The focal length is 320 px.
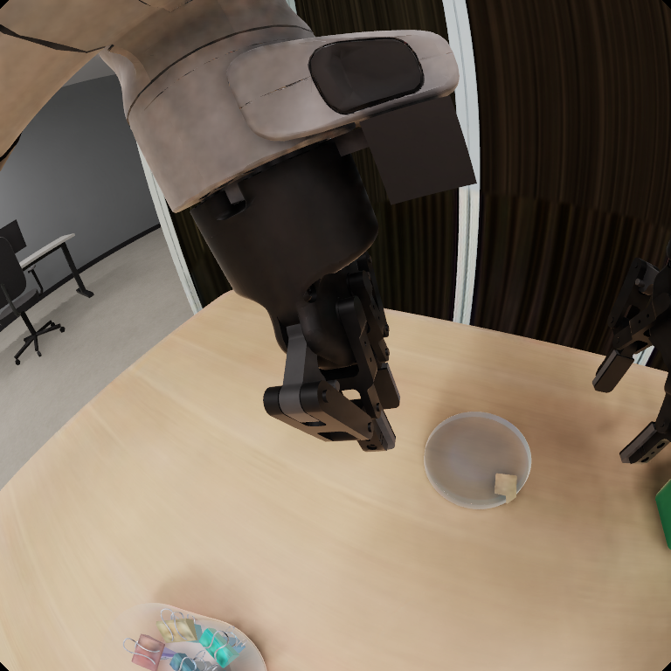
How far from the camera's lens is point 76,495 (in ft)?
0.818

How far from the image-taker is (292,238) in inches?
4.28

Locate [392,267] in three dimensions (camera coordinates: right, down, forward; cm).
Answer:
(19.3, -22.8, 105.9)

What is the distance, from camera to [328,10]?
633 mm

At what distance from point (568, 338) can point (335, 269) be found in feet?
3.097

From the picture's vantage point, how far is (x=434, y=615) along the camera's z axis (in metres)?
0.153

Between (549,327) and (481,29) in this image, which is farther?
(549,327)

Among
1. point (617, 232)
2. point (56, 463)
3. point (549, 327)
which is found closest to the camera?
point (56, 463)

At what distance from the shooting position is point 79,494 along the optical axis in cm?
25.0

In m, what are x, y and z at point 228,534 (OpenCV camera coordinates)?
(-0.089, 0.165, 0.223)

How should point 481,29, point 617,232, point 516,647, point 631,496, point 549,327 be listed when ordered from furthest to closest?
1. point 549,327
2. point 617,232
3. point 481,29
4. point 631,496
5. point 516,647

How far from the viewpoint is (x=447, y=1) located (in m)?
0.411

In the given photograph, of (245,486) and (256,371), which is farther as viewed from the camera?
(256,371)

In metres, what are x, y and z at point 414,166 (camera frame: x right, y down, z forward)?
(0.021, -0.045, 0.076)

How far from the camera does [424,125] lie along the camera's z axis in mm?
69

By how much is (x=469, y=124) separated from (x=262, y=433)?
2.502ft

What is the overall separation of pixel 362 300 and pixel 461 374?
0.710 feet

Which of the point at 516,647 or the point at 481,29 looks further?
the point at 481,29

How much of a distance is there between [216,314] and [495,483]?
1.545 ft

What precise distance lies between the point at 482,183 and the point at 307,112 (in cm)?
77.1

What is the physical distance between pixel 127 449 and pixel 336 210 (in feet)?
1.164

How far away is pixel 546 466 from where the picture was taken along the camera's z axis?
0.227m

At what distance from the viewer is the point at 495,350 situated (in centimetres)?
35.5
